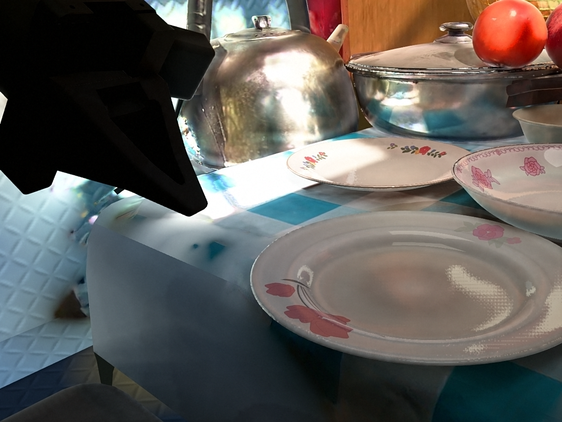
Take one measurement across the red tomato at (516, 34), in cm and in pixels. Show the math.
True span: about 6.8 cm
Endpoints: (472, 34), (546, 34)
Span in the image = 546 - 472 = 74 px
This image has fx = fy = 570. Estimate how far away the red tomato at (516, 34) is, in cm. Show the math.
Depth = focal length * true span / span in the image = 570 * 6.8 / 74 = 52.4 cm
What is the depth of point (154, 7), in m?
0.857
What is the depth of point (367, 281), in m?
0.322
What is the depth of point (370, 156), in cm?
57.9
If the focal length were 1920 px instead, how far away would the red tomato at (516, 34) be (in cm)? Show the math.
Depth = focal length * true span / span in the image = 1920 * 6.8 / 74 = 176.4 cm
